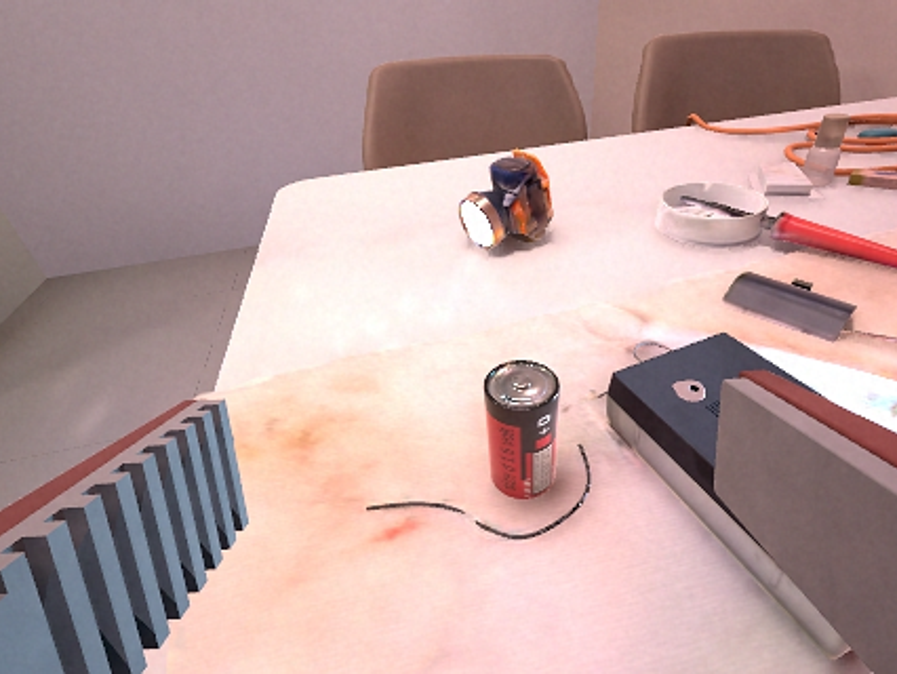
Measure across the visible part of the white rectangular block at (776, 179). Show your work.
Physical size ~ 6.4 cm
Opposite edges: (747, 178), (810, 181)
Size in pixels = sqrt((810 - 747)**2 + (181 - 178)**2) = 63 px
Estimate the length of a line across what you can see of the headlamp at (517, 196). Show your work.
Physical size ~ 8.0 cm
Opposite edges: (459, 207), (549, 191)
Size in pixels = sqrt((549 - 459)**2 + (207 - 191)**2) = 91 px
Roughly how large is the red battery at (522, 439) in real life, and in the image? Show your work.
Physical size ~ 6.3 cm
Opposite edges: (522, 360), (522, 499)
Size in pixels = 499 - 360 = 139 px
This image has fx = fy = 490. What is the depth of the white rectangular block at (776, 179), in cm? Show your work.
Distance from the camera = focal length * physical size / size in pixels = 490 * 6.4 / 63 = 49.8 cm
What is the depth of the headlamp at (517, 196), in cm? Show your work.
Distance from the camera = focal length * physical size / size in pixels = 490 * 8.0 / 91 = 43.1 cm
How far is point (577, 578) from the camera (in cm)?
19.3
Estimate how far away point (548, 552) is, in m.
0.20
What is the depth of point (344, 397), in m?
0.29
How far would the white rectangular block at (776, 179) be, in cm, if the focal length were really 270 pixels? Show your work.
Distance from the camera = focal length * physical size / size in pixels = 270 * 6.4 / 63 = 27.4 cm
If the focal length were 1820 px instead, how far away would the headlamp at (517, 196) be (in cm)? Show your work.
Distance from the camera = focal length * physical size / size in pixels = 1820 * 8.0 / 91 = 160.0 cm
